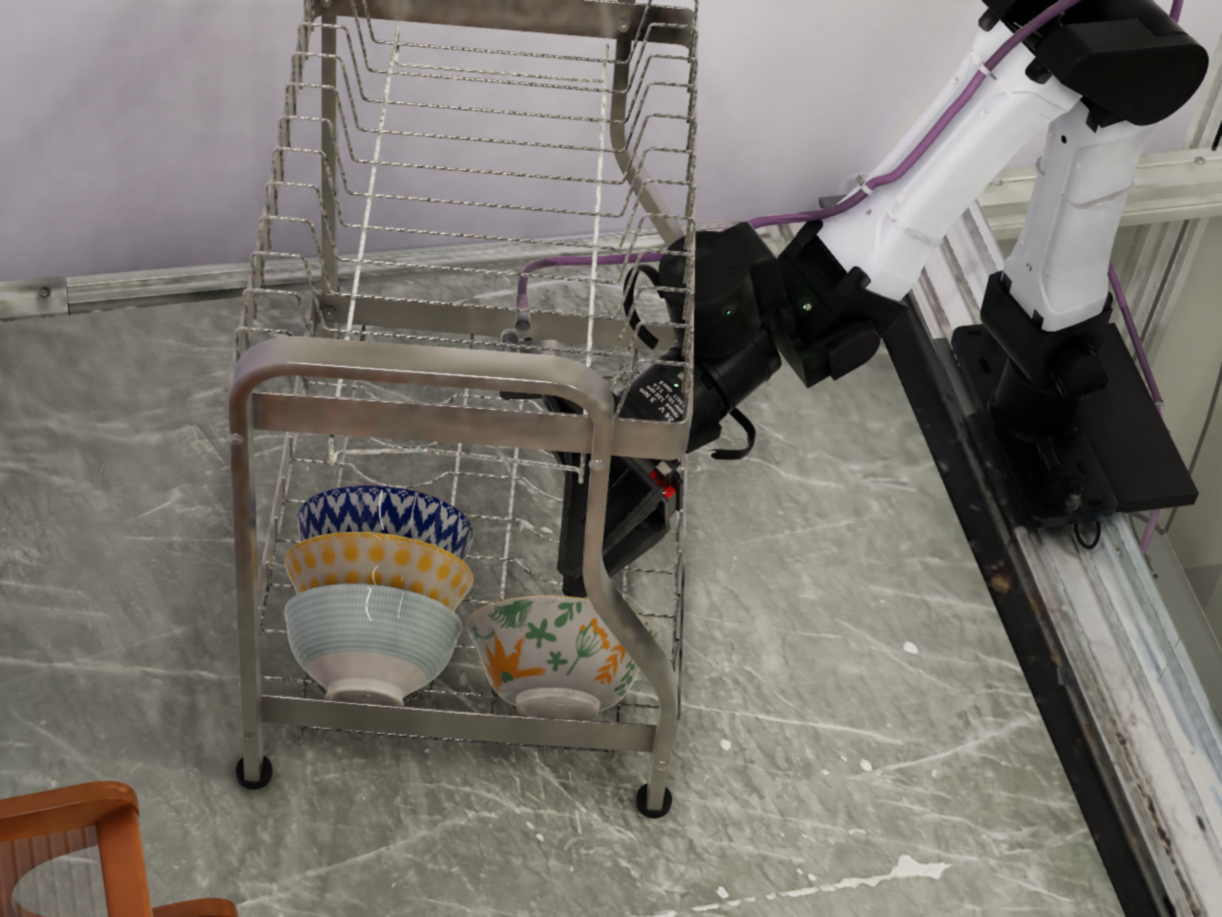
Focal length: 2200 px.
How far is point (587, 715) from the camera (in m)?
1.406
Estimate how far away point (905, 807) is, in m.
1.461
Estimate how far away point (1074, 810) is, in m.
1.470
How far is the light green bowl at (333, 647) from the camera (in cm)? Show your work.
Actual size ≈ 10.5 cm
Opposite edges: (288, 636), (453, 650)
Size in the image = sqrt((453 - 288)^2 + (650 - 636)^2) = 166 px
Distance from the camera = focal length * actual size / size in the image = 2200 * 10.5 / 166 = 139.2 cm
